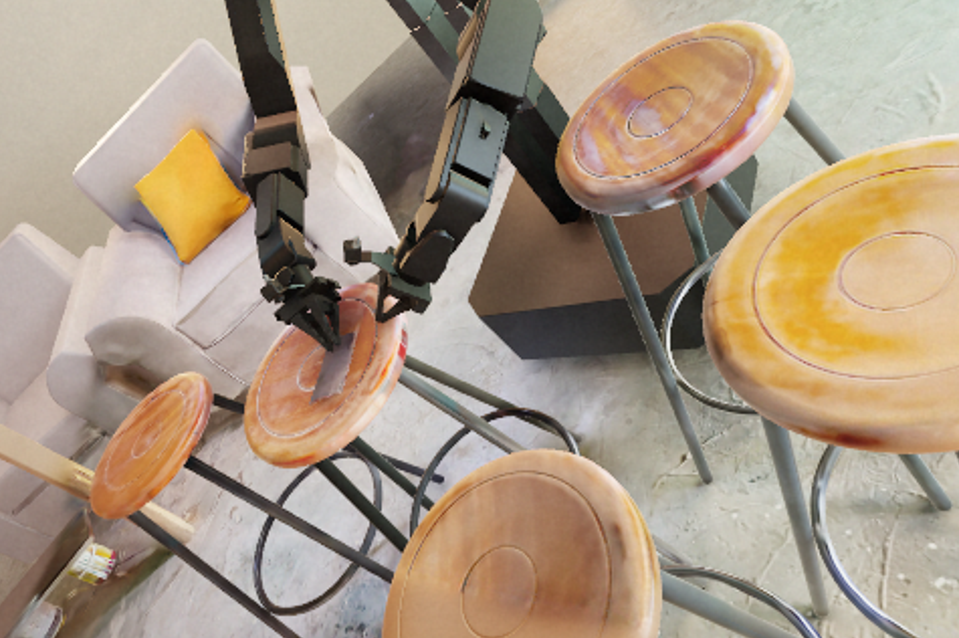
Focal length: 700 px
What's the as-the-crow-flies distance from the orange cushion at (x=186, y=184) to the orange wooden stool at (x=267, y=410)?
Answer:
1782 mm
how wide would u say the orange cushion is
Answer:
358 mm
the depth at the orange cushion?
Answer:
2655 mm
